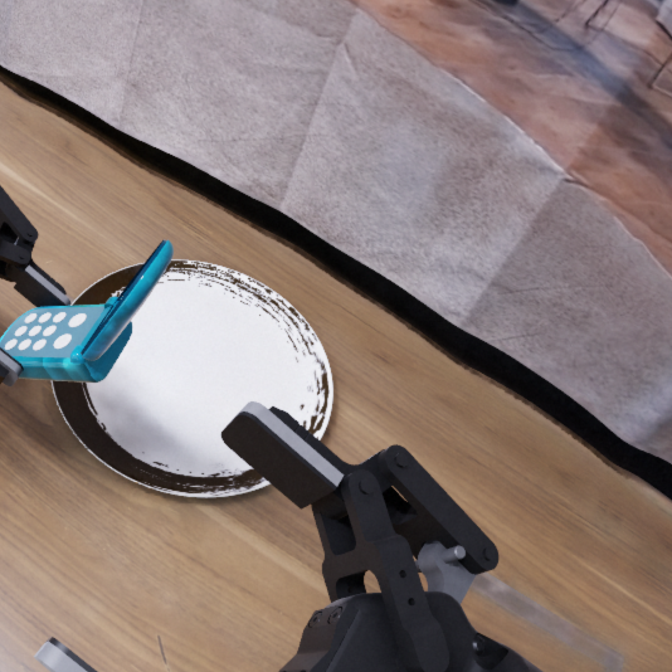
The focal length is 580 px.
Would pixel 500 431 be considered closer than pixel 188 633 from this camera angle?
No

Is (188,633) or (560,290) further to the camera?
(560,290)

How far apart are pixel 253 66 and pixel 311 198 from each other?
0.485ft

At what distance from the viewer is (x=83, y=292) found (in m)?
0.51

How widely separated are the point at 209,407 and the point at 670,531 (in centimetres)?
56.5

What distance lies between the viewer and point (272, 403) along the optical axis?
20.63 inches

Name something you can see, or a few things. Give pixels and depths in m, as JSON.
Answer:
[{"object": "teal rounded box", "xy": [103, 334], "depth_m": 0.264}]

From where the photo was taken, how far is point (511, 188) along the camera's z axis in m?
0.48

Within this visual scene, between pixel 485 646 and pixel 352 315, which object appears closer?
pixel 485 646

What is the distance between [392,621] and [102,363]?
0.22 m

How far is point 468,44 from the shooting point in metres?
0.42

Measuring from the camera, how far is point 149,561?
394mm

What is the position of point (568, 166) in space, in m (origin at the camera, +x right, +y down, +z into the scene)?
(0.194, -0.142, 0.443)

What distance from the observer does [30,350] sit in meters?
0.30

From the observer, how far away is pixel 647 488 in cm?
63.8

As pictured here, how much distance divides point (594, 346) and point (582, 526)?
0.647 ft

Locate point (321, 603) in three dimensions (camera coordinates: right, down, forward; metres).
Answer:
(-0.011, 0.210, 0.421)

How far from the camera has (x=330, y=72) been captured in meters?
0.49
